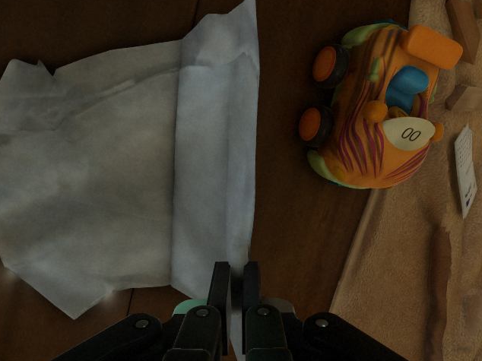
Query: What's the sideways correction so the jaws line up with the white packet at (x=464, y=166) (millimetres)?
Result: Right by 203 mm
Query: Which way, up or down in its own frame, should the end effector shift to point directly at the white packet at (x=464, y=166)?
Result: Up
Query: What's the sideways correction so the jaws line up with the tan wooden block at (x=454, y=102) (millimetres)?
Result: Right by 178 mm
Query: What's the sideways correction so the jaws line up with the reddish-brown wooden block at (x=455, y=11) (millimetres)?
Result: Right by 173 mm
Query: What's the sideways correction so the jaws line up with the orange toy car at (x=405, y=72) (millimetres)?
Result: Right by 108 mm
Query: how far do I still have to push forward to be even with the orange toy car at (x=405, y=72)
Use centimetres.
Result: Approx. 9.3 cm
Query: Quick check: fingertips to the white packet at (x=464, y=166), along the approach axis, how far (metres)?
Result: Approx. 0.167 m
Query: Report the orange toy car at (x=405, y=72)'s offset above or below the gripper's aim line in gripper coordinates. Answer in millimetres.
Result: Up by 100 mm
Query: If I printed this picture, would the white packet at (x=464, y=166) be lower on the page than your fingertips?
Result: No
